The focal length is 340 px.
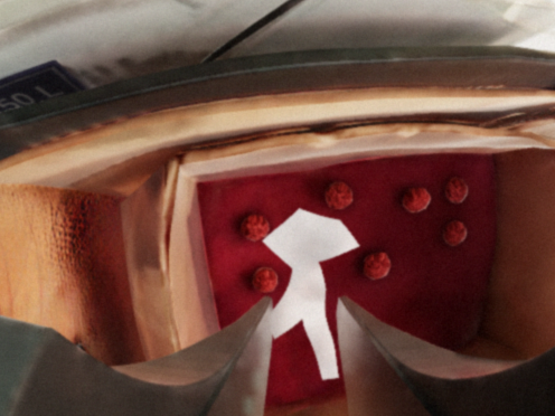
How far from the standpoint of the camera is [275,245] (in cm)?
12.2

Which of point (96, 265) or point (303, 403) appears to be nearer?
point (96, 265)

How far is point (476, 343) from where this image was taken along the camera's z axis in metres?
0.398

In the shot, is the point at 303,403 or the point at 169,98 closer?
the point at 169,98

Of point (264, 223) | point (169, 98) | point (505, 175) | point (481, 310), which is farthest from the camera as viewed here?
point (481, 310)

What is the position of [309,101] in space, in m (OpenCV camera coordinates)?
(0.013, -0.044, 0.135)

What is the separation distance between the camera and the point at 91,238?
257mm

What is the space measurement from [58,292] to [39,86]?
14.6cm

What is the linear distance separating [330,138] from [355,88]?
45mm

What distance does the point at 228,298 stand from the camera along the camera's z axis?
1.139 ft

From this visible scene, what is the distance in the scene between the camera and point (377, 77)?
0.621 feet

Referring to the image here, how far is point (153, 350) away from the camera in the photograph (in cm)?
22.8

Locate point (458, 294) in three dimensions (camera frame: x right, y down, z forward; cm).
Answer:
(23.2, 11.3, 38.9)

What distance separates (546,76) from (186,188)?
32.8 cm

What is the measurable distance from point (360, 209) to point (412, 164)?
0.231 feet

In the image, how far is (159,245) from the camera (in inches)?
7.36

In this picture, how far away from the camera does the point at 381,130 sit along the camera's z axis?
195 mm

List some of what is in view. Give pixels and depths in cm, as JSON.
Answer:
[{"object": "brown cardboard box", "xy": [530, 186], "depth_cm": 31.5}, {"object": "white scrap", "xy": [318, 238], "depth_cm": 11.1}]
